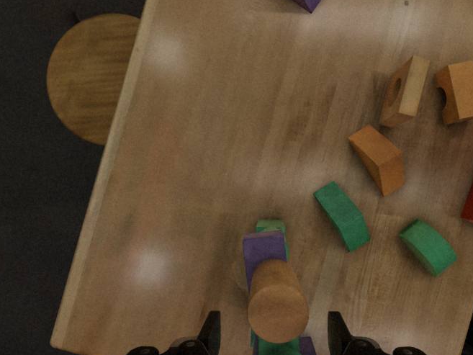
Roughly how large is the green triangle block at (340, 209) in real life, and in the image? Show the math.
Actual size ≈ 10.3 cm
Edges: (325, 185), (363, 244)
Size in pixels = √((363 - 325)² + (244 - 185)²) = 70 px
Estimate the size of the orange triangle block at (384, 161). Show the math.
Actual size ≈ 10.3 cm
Edges: (363, 127), (400, 187)
Size in pixels = √((400 - 363)² + (187 - 127)²) = 70 px
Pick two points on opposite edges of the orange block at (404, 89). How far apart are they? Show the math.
Actual size ≈ 9.6 cm
Edges: (394, 127), (413, 55)
Size in pixels = √((413 - 394)² + (127 - 55)²) = 74 px
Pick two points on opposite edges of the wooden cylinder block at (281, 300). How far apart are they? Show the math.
Actual size ≈ 3.7 cm
Edges: (248, 300), (305, 300)
Size in pixels = 305 - 248 = 57 px
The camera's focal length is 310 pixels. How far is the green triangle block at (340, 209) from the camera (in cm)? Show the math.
Depth = focal length × actual size / size in pixels = 310 × 10.3 / 70 = 45.6 cm
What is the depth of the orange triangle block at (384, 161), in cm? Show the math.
Depth = focal length × actual size / size in pixels = 310 × 10.3 / 70 = 45.6 cm
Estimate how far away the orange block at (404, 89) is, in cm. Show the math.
Depth = focal length × actual size / size in pixels = 310 × 9.6 / 74 = 40.2 cm
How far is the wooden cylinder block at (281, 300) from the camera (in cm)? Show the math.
Depth = focal length × actual size / size in pixels = 310 × 3.7 / 57 = 20.1 cm
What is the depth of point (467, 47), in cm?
46.1
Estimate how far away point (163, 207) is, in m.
0.463
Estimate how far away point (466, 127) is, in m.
0.461
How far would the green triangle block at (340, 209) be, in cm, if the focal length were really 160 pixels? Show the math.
Depth = focal length × actual size / size in pixels = 160 × 10.3 / 70 = 23.5 cm
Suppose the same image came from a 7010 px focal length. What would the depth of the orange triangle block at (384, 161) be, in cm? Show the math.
Depth = focal length × actual size / size in pixels = 7010 × 10.3 / 70 = 1031.5 cm
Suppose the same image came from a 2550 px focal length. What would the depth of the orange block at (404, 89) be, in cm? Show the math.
Depth = focal length × actual size / size in pixels = 2550 × 9.6 / 74 = 330.8 cm
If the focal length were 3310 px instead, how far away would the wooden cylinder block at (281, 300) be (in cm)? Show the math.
Depth = focal length × actual size / size in pixels = 3310 × 3.7 / 57 = 214.9 cm
